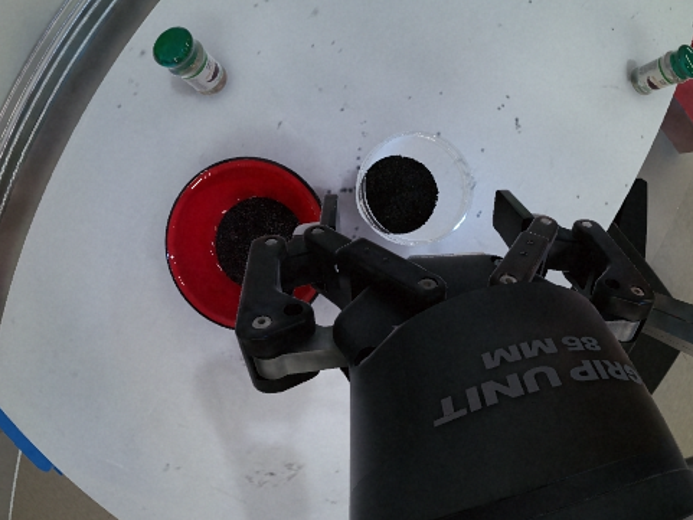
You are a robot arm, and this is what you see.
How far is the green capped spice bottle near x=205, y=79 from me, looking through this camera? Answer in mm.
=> Somewhere near 318 mm.
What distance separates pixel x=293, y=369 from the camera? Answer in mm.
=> About 111 mm.
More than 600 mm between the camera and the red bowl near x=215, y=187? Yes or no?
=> No
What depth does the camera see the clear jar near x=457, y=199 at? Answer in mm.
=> Somewhere near 227 mm.
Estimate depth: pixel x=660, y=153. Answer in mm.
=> The camera is 854 mm from pixel x=660, y=153.
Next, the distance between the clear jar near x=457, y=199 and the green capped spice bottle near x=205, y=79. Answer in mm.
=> Roughly 264 mm in a straight line.
